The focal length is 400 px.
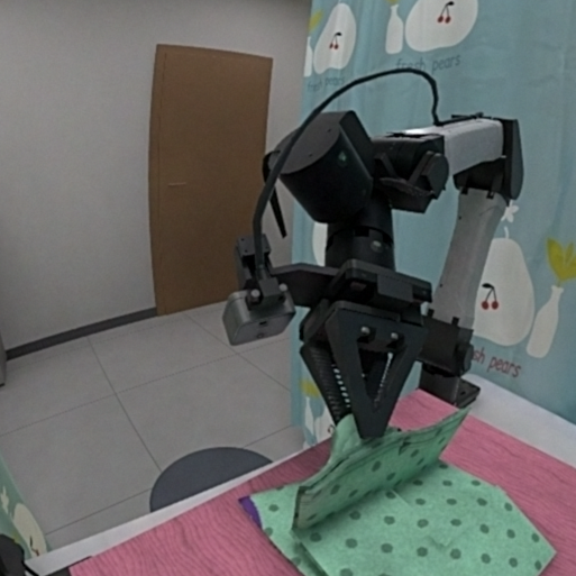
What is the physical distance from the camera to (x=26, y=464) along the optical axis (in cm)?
142.8

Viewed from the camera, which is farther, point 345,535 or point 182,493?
point 182,493

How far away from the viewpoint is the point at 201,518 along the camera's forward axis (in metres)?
0.29

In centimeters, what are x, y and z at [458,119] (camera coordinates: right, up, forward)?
(18.8, 20.9, 41.6)

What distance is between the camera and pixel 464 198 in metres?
0.51

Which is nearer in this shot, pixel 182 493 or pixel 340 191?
pixel 340 191

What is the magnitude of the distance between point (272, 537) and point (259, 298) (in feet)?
0.60

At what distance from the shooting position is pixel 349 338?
24.0 centimetres

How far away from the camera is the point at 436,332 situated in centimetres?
50.8

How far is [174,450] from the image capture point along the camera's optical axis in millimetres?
1561

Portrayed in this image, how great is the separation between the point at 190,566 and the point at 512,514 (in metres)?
0.26

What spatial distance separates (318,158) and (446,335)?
1.131ft

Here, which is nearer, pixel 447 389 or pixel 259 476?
pixel 259 476

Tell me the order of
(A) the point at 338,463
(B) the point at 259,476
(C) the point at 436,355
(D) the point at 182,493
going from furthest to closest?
(D) the point at 182,493 → (C) the point at 436,355 → (B) the point at 259,476 → (A) the point at 338,463

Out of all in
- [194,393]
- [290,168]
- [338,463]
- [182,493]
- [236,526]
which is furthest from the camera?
[194,393]

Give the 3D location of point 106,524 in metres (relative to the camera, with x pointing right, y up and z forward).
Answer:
(-0.701, -0.786, 1.150)

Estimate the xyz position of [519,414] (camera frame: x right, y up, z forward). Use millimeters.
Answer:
(384, -204, 555)

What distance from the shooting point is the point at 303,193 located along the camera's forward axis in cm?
27.6

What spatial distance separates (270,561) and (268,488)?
0.266 ft

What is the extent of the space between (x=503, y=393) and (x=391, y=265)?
497 millimetres

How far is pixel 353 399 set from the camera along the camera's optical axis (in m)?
0.23

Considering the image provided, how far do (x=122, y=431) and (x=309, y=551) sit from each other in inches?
68.04

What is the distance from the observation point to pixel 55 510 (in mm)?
1193
